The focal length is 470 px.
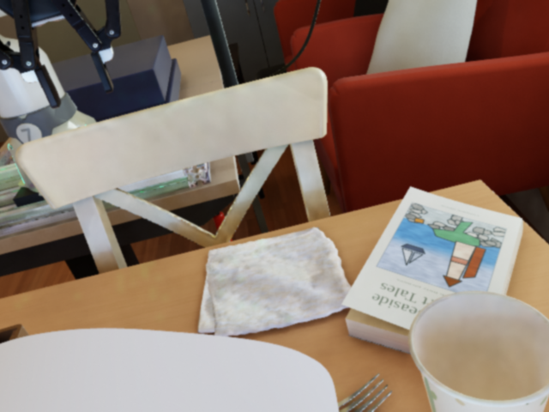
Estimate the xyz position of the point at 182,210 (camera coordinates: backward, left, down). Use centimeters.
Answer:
(-84.2, 16.5, 0.8)

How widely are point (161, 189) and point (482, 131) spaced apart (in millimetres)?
889

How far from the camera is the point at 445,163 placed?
51.86 inches

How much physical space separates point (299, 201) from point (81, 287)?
1523mm

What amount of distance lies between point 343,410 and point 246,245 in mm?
266

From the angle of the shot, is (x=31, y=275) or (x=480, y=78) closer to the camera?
(x=480, y=78)

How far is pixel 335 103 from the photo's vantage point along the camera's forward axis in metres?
1.19

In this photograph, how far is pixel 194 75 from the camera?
4.628 ft

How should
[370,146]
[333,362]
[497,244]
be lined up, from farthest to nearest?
1. [370,146]
2. [497,244]
3. [333,362]

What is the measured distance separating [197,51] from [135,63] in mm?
560

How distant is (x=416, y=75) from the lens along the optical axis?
3.817ft

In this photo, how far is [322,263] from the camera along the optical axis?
0.55m

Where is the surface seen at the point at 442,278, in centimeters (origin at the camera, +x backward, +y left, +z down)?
(-45.5, -16.1, 7.0)

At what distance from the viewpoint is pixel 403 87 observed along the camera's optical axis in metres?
1.17

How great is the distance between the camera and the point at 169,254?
1968 millimetres

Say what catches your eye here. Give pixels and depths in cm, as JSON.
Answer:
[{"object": "folded white towel", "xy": [259, 272], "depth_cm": 55.9}, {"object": "white chair", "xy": [57, 168], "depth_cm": 63.9}, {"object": "paper cup", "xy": [466, 349], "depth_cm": 35.2}]

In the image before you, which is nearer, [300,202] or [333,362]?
[333,362]

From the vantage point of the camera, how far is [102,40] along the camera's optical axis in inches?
16.73
